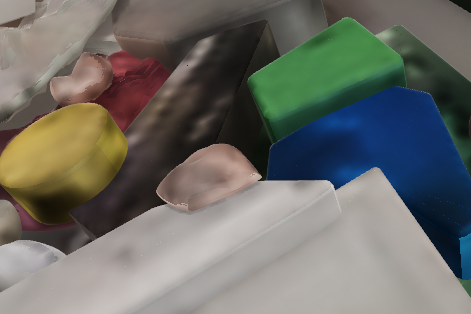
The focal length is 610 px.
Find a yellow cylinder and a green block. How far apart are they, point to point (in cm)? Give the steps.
Yellow cylinder: at (50, 150), depth ~ 20.7 cm
Green block: at (314, 90), depth ~ 21.5 cm
Offset in the image plane ~ 9.2 cm
Depth offset = 21.5 - 20.7 = 0.8 cm
Total distance = sqrt(offset in the image plane**2 + depth offset**2) = sqrt(9.2**2 + 0.8**2) = 9.2 cm
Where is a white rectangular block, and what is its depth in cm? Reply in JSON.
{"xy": [225, 235], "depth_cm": 15.7}
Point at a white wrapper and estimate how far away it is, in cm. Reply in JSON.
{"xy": [19, 53], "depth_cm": 24.1}
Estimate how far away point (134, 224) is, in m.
0.166
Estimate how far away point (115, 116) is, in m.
0.247
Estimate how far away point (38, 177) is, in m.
0.200
